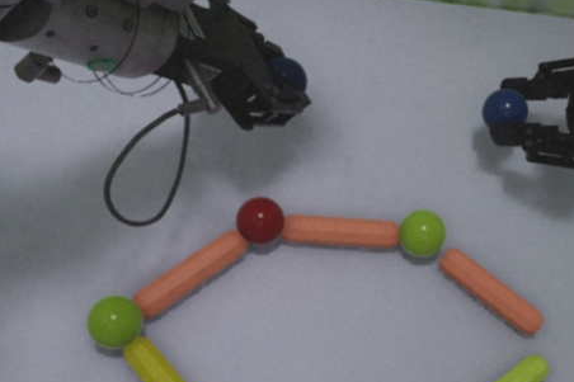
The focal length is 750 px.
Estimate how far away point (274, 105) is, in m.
0.454
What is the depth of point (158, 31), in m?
0.370
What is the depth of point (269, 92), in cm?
44.6
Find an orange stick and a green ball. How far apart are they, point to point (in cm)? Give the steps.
Orange stick: at (295, 225), depth ≈ 52.1 cm
Green ball: at (429, 235), depth ≈ 52.2 cm
Difference across the image ≈ 9.4 cm
Depth difference = 52.2 − 52.1 = 0.1 cm
Total distance = √(difference across the image² + depth difference²) = √(9.4² + 0.1²) = 9.4 cm
